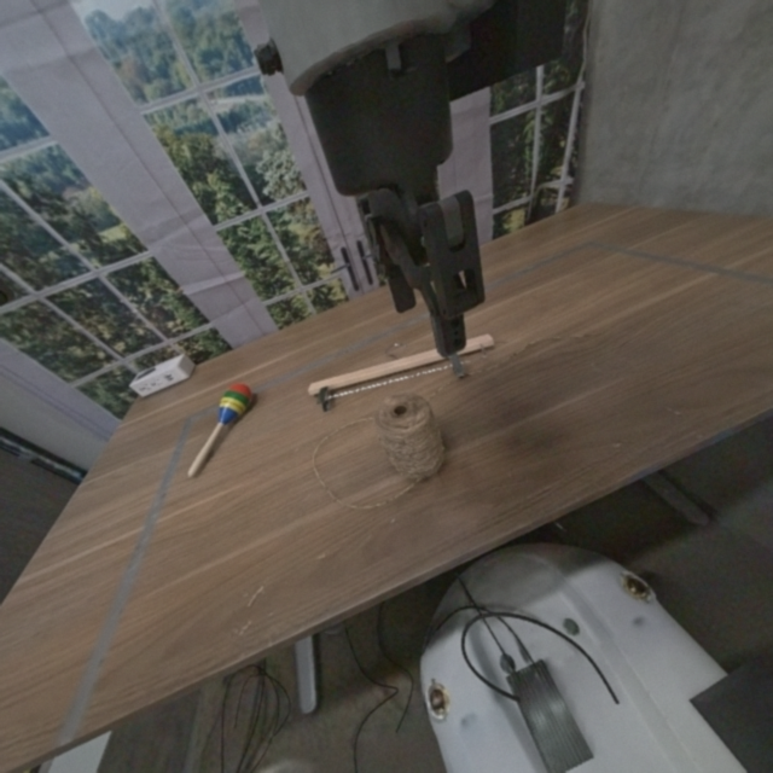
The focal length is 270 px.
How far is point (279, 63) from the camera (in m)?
0.13
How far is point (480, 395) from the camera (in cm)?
42.3
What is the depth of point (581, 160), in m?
0.84
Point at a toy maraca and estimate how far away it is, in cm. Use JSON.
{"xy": [230, 402], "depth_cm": 53.4}
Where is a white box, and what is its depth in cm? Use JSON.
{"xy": [156, 381], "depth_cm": 73.5}
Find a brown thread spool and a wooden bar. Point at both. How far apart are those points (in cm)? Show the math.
Brown thread spool: at (402, 420), depth: about 29.5 cm
Wooden bar: at (482, 342), depth: about 48.0 cm
Offset across the image: about 18.9 cm
Depth offset = 48.0 - 29.5 = 18.5 cm
Total distance = sqrt(offset across the image^2 + depth offset^2) = sqrt(18.9^2 + 18.5^2) = 26.4 cm
